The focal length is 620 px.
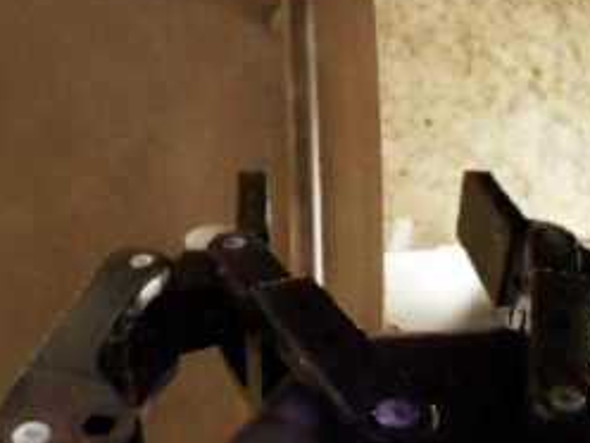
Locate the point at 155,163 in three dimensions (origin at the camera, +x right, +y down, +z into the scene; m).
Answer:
(-0.057, -0.024, 0.249)

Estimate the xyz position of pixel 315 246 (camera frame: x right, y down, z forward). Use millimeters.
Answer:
(8, 9, 234)

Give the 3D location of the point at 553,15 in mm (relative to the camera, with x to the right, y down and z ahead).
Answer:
(294, -233, 636)

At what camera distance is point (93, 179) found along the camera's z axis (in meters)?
0.243

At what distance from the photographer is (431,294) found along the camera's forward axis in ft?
1.995

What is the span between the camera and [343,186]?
0.269 meters

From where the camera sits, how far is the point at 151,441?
254mm

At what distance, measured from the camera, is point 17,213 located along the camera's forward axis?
0.236 metres

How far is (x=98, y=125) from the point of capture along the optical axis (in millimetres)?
242

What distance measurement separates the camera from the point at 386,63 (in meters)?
0.589

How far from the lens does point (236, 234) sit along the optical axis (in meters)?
0.127

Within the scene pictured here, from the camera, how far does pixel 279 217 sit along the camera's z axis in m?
0.263
